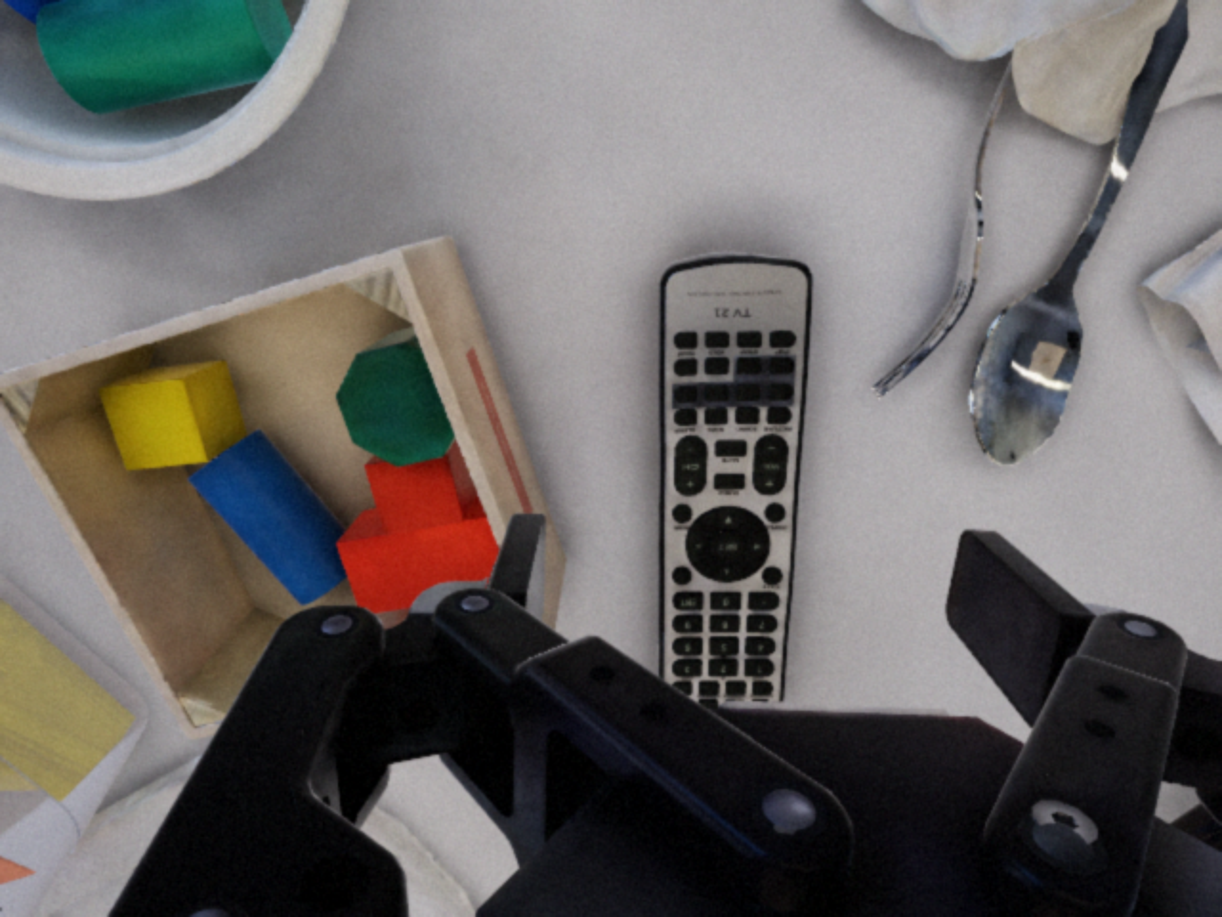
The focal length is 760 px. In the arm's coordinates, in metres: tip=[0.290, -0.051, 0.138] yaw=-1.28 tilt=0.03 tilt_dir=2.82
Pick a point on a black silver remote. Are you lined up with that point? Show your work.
Black silver remote: at (726, 335)
Going straight down, the gripper lands at: (702, 420)
Offset right in the image ≈ 0.004 m
Offset up in the image ≈ 0.029 m
Image right, in the arm's axes = (cos(yaw), sin(yaw)) = (cos(-1.28), sin(-1.28)) = (0.287, -0.958)
Image up, in the arm's axes = (-sin(yaw), cos(yaw)) = (0.958, 0.287)
Move = offset right · image right + offset up · image up = 0.004 · (0.287, -0.958) + 0.029 · (0.958, 0.287) = (0.029, 0.004) m
Goal = tip + move = (0.290, -0.051) + (0.029, 0.004) = (0.319, -0.047) m
Length of the move = √(0.029² + 0.004²) = 0.029 m
Lined up (within 0.02 m)? 0.029 ≥ 0.02, so no
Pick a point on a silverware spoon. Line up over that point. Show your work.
Silverware spoon: at (1049, 335)
Going straight down, the gripper lands at: (702, 420)
Offset right in the image ≈ 0.120 m
Offset up in the image ≈ 0.031 m
Image right, in the arm's axes = (cos(yaw), sin(yaw)) = (cos(-1.28), sin(-1.28)) = (0.287, -0.958)
Image up, in the arm's axes = (-sin(yaw), cos(yaw)) = (0.958, 0.287)
Move = offset right · image right + offset up · image up = 0.120 · (0.287, -0.958) + 0.031 · (0.958, 0.287) = (0.064, -0.106) m
Goal = tip + move = (0.290, -0.051) + (0.064, -0.106) = (0.354, -0.157) m
Length of the move = √(0.064² + (-0.106)²) = 0.124 m
Lined up to begin with (within 0.02 m)? 0.124 ≥ 0.02, so no
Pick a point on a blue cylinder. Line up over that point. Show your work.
Blue cylinder: at (279, 514)
Going straight down, the gripper lands at: (702, 420)
Offset right in the image ≈ -0.145 m
Offset up in the image ≈ -0.039 m
Image right, in the arm's axes = (cos(yaw), sin(yaw)) = (cos(-1.28), sin(-1.28)) = (0.287, -0.958)
Image up, in the arm's axes = (-sin(yaw), cos(yaw)) = (0.958, 0.287)
Move = offset right · image right + offset up · image up = -0.145 · (0.287, -0.958) + (-0.039) · (0.958, 0.287) = (-0.079, 0.128) m
Goal = tip + move = (0.290, -0.051) + (-0.079, 0.128) = (0.211, 0.077) m
Length of the move = √((-0.079)² + 0.128²) = 0.150 m
Lined up to begin with (within 0.02 m)? 0.150 ≥ 0.02, so no
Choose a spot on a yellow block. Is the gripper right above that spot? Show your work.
Yellow block: at (188, 405)
Going straight down, the gripper lands at: (702, 420)
Offset right in the image ≈ -0.170 m
Offset up in the image ≈ 0.000 m
Image right, in the arm's axes = (cos(yaw), sin(yaw)) = (cos(-1.28), sin(-1.28)) = (0.287, -0.958)
Image up, in the arm's axes = (-sin(yaw), cos(yaw)) = (0.958, 0.287)
Move = offset right · image right + offset up · image up = -0.170 · (0.287, -0.958) + 0.000 · (0.958, 0.287) = (-0.049, 0.163) m
Goal = tip + move = (0.290, -0.051) + (-0.049, 0.163) = (0.241, 0.112) m
Length of the move = √((-0.049)² + 0.163²) = 0.170 m
Lined up (within 0.02 m)? 0.170 ≥ 0.02, so no
